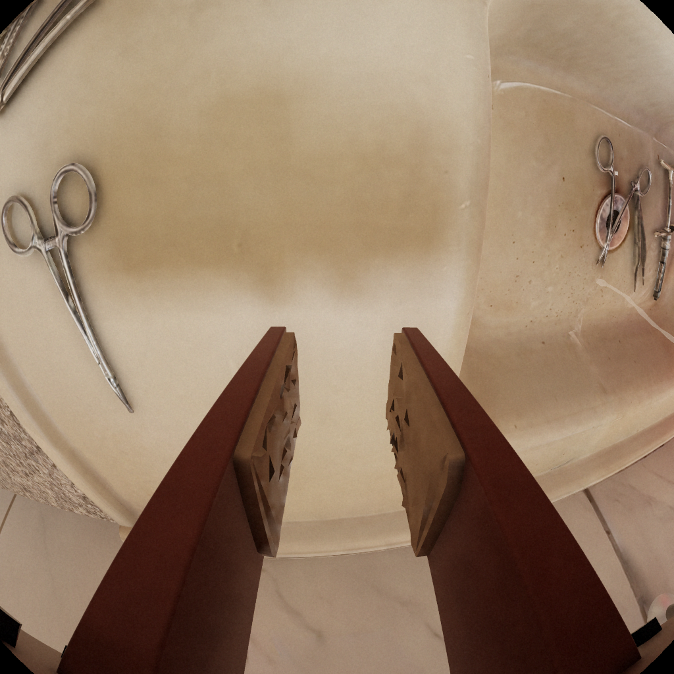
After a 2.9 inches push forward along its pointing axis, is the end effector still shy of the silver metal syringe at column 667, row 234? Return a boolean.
true

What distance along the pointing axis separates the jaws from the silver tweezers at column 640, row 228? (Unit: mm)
159 millimetres

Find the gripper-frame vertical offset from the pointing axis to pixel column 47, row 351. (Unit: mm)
down by 16 millimetres

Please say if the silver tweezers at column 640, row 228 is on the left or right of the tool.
right

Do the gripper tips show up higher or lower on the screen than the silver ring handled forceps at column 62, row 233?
lower

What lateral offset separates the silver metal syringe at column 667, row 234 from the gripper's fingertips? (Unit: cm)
right by 36.6 centimetres

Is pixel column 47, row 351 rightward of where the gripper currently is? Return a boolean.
false

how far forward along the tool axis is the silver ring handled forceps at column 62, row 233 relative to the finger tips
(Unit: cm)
3.2 centimetres

